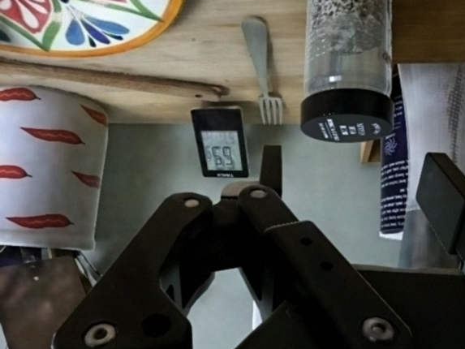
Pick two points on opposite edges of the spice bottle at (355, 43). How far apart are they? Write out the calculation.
Physical size ≈ 4.5 cm
Edge pixels: (306, 43), (390, 43)
Size in pixels = 390 - 306 = 84 px
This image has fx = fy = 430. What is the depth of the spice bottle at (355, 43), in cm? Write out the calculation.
Depth = focal length × physical size / size in pixels = 430 × 4.5 / 84 = 23.0 cm
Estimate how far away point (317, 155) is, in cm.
54.0
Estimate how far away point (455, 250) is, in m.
0.138
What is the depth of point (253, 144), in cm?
55.7
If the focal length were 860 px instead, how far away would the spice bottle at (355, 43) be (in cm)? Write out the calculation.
Depth = focal length × physical size / size in pixels = 860 × 4.5 / 84 = 46.1 cm
